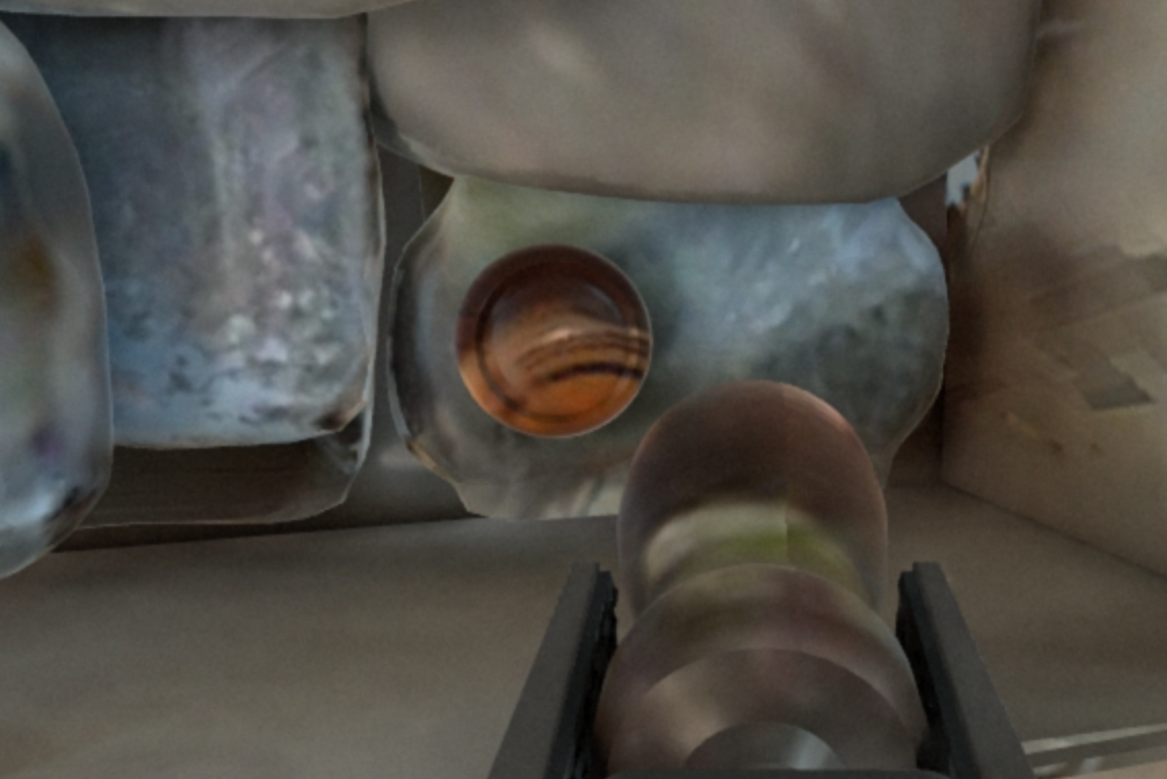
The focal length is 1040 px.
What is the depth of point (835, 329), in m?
0.409
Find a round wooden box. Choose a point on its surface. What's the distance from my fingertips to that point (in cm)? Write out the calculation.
Where the fingertips would meet: pixel (755, 629), depth ~ 16.4 cm
Round wooden box: pixel (568, 309), depth ~ 34.6 cm
Forward = object depth - fingertip depth = 34.6 - 16.4 = 18.2 cm
Right of the fingertips ~ -6.0 cm
Down from the fingertips ~ -7.4 cm
Straight-line distance = sqrt(forward**2 + right**2 + down**2) = sqrt(18.2**2 + (-6.0)**2 + (-7.4)**2) = 20.5 cm
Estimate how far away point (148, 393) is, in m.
0.328
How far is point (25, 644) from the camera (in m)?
0.330
